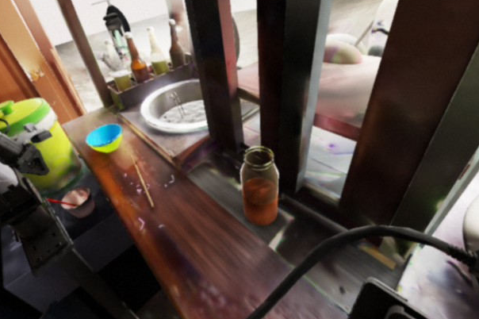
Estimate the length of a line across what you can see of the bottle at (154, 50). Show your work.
Real size ≈ 18.6 cm
Endpoints: (149, 32), (162, 73)
Size in the image = √((162 − 149)² + (73 − 32)²) = 43 px
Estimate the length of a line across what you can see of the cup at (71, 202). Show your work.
Real size ≈ 8.8 cm
Endpoints: (68, 192), (77, 217)
Size in the image = √((77 − 68)² + (217 − 192)²) = 27 px
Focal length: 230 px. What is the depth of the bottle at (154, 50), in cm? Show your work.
Depth = focal length × real size / size in the image = 230 × 18.6 / 43 = 99.5 cm
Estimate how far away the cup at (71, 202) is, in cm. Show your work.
Depth = focal length × real size / size in the image = 230 × 8.8 / 27 = 75.0 cm
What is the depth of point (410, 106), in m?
0.284
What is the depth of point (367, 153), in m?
0.355
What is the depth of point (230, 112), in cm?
56.8
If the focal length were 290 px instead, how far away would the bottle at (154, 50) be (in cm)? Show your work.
Depth = focal length × real size / size in the image = 290 × 18.6 / 43 = 125.4 cm
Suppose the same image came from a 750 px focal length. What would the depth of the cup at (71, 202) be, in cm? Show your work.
Depth = focal length × real size / size in the image = 750 × 8.8 / 27 = 244.4 cm
